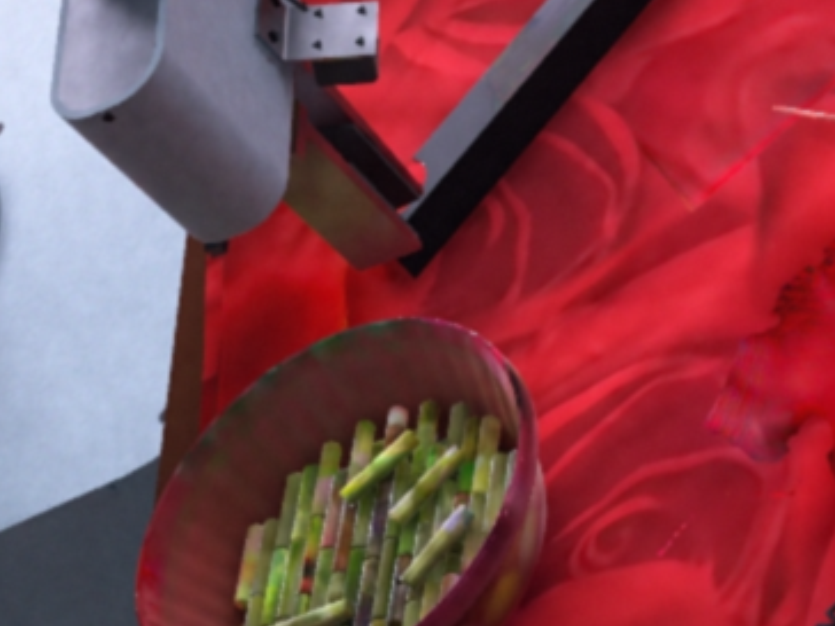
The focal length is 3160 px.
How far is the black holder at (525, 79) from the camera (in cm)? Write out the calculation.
Actual span ≈ 3.6 cm
Edges: (497, 56), (559, 108)
Span in pixels = √((559 − 497)² + (108 − 56)²) = 81 px
Distance = focal length × actual span / span in pixels = 3160 × 3.6 / 81 = 140.4 cm
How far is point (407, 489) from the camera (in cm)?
123.0
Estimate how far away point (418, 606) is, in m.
1.185
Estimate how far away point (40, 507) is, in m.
1.702
